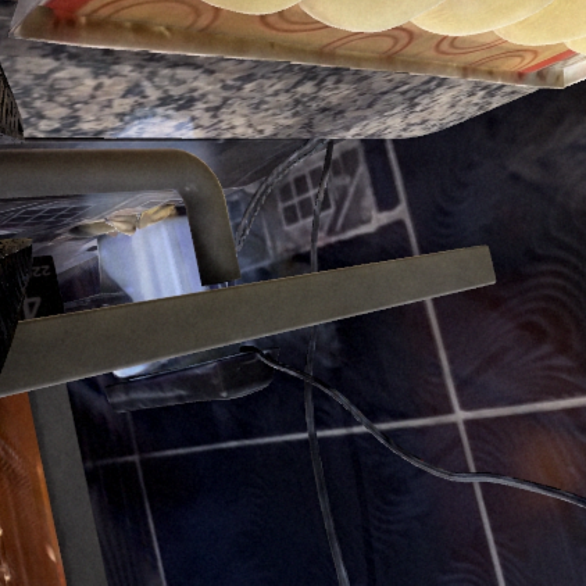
pointing at the oven door seen at [317, 299]: required horizontal and vertical move
Tell me briefly.
Shift it 65 mm to the right and 41 mm down.
Compute the distance along the gripper's forward axis from the finger tips to the oven door seen at [317, 299]. Tell me briefly.
103 mm or so.
Looking at this wrist-camera photo, should the end effector go up or down to be pointed right at the point at [49, 114]? Tell me briefly.
Camera frame says up.
Is the point at [17, 78] inside 90 mm of the manipulator's finger tips? (Y/N)
N
How much approach distance remains between the fingertips and the point at [49, 114]? Tell me briefly.
About 150 mm along the axis.
